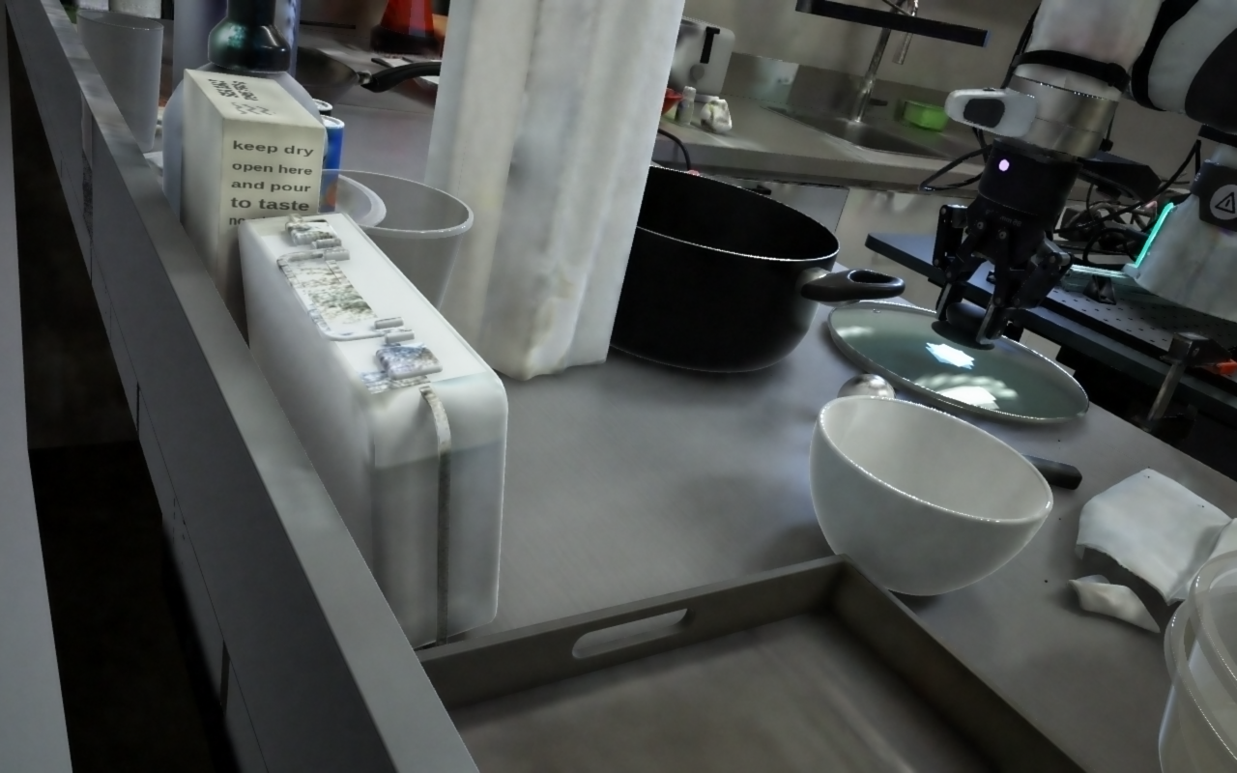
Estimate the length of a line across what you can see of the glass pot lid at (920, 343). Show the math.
Actual size ~ 24.6 cm
Edges: (829, 313), (1089, 400)
Apparent size = sqrt((1089 - 829)**2 + (400 - 313)**2) = 274 px
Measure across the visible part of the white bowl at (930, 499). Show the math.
Actual size ~ 11.9 cm
Edges: (813, 427), (1010, 559)
Apparent size = sqrt((1010 - 813)**2 + (559 - 427)**2) = 237 px
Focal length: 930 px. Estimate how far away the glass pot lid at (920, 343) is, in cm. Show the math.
Distance from the camera = focal length * actual size / apparent size = 930 * 24.6 / 274 = 83.5 cm
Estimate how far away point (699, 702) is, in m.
0.398
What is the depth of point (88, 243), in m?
0.707
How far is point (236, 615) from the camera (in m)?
0.354
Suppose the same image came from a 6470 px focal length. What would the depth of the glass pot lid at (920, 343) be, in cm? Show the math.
Distance from the camera = focal length * actual size / apparent size = 6470 * 24.6 / 274 = 580.9 cm
